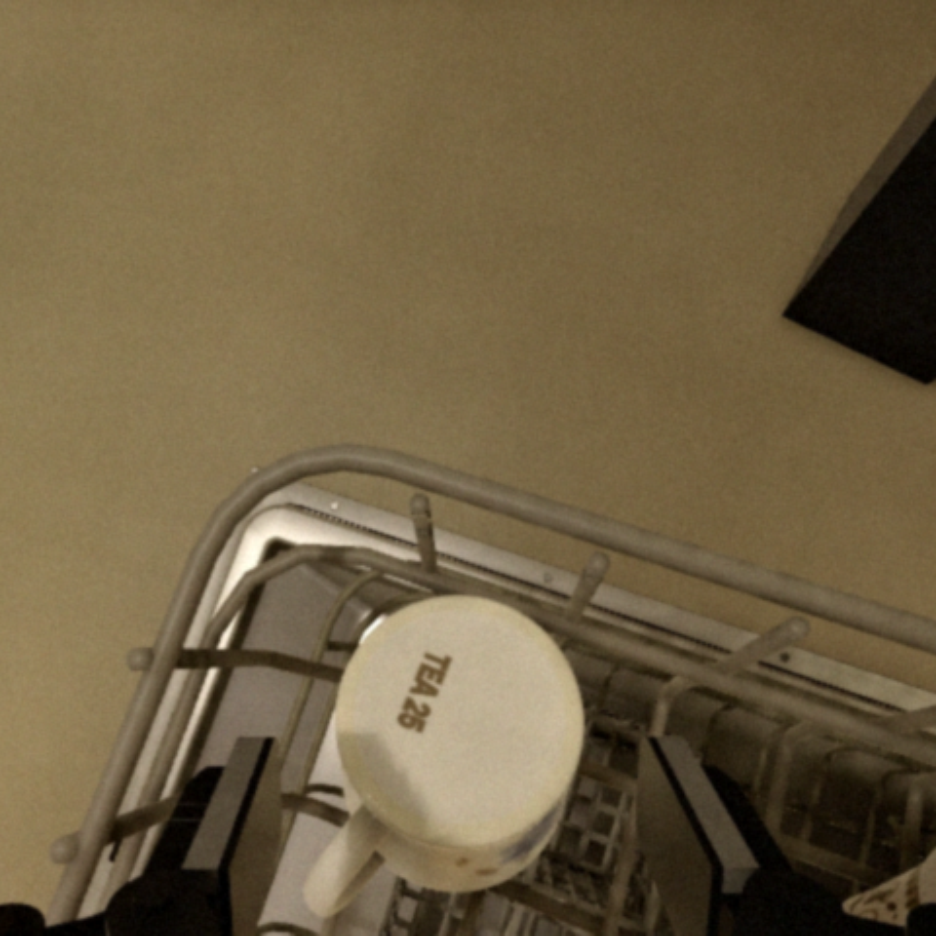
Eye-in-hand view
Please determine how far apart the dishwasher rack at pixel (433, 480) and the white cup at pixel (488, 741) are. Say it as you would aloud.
six centimetres
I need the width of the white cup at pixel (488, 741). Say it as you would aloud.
five centimetres
